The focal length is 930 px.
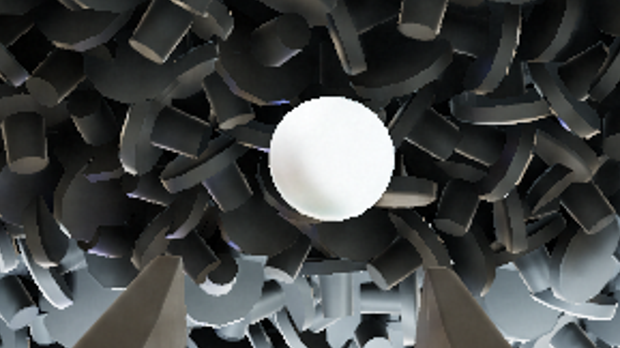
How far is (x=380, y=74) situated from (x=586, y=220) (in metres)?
0.041

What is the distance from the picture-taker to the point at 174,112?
0.131m

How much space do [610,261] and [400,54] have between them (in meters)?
0.053

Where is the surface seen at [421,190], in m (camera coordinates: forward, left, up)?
(0.134, -0.016, -0.002)

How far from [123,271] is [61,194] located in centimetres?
1.8

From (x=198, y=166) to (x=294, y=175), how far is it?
0.019 metres

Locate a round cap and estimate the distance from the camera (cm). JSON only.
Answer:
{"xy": [342, 168], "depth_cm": 11.6}

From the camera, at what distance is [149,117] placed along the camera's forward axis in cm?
12.6

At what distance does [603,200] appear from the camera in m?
0.139

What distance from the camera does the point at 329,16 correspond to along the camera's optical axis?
0.388ft

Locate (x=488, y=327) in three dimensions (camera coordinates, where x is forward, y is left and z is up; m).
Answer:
(0.093, -0.018, -0.015)

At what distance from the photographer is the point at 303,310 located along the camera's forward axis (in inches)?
5.97

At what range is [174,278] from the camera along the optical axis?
0.339 ft

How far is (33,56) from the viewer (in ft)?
0.422

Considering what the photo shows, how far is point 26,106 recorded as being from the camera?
5.09 inches
